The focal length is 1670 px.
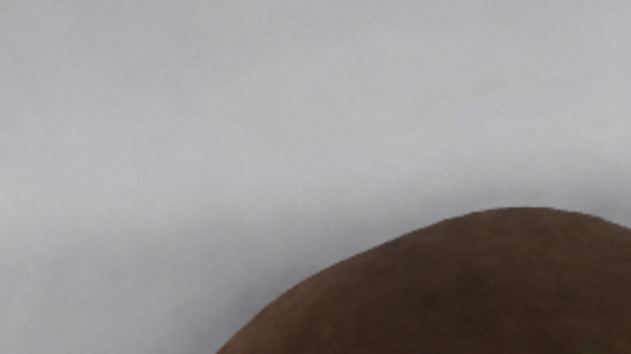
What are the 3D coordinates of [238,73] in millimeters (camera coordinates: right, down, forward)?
(-9, -12, 200)

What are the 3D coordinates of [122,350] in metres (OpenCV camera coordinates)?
(-0.024, 0.021, 0.208)

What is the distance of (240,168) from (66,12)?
27mm

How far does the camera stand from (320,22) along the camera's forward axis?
198mm

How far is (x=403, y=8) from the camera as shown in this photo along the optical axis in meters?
0.197

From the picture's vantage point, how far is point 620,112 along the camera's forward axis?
7.76 inches

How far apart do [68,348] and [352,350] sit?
73 millimetres

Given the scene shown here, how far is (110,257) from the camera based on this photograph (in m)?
0.206

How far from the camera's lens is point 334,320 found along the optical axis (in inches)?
5.91

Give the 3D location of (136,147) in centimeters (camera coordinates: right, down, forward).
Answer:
(-2.1, -0.3, 20.3)

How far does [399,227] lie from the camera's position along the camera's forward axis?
202 mm

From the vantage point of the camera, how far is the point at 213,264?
0.673 feet

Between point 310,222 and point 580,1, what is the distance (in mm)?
42

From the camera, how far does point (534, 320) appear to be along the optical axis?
144 mm

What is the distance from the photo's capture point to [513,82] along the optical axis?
0.197 metres
